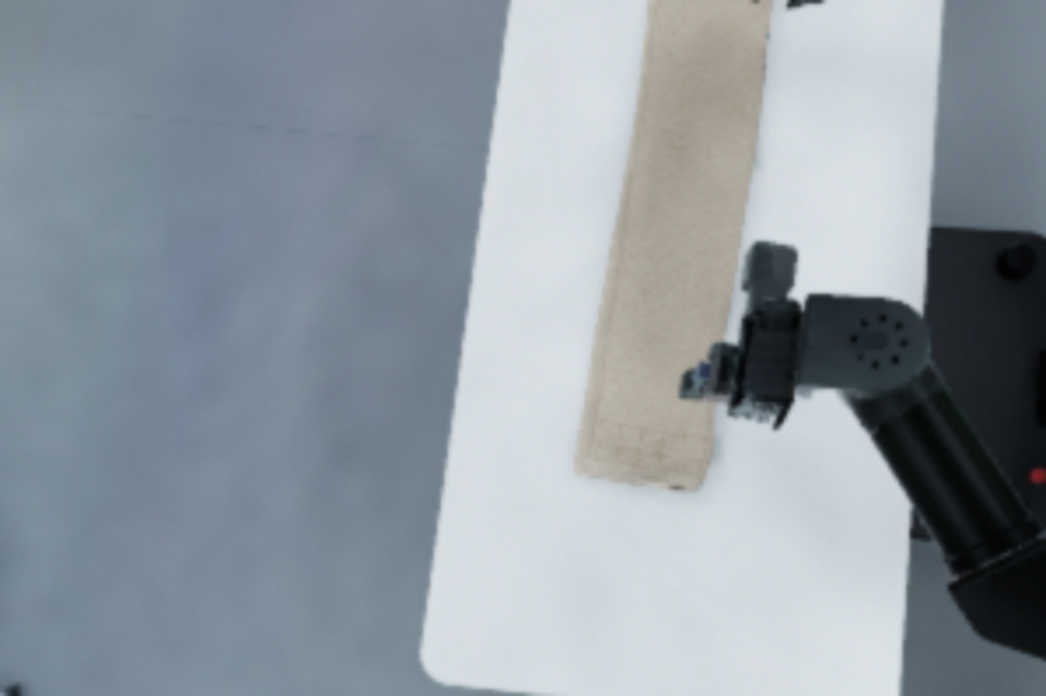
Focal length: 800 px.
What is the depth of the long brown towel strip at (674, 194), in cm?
104.9
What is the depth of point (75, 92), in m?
1.96
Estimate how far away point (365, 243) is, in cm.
188.7
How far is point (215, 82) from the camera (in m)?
1.95
